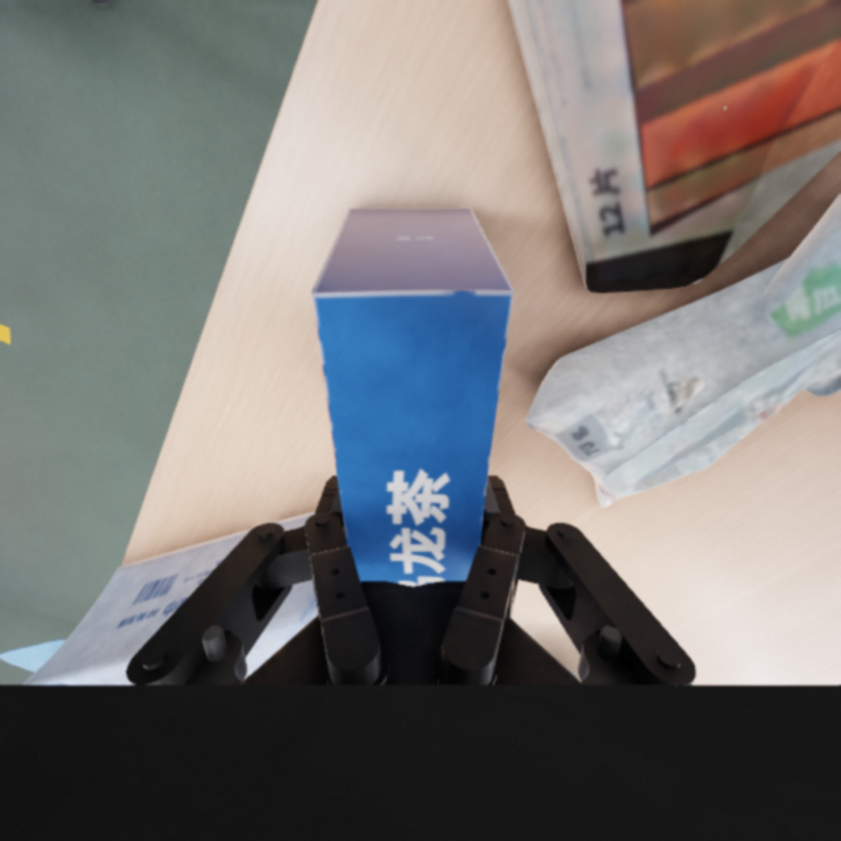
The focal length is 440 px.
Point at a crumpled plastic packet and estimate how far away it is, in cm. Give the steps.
Position in the image: (635, 436)
Edge pixels: (682, 306), (753, 428)
Size in pixels = sqrt((753 - 682)**2 + (428 - 306)**2) = 141 px
True size ~ 6.6 cm
Depth = focal length * true size / size in pixels = 440 * 6.6 / 141 = 20.6 cm
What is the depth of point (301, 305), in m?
0.205
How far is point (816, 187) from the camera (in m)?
0.176
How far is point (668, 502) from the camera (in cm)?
28.7
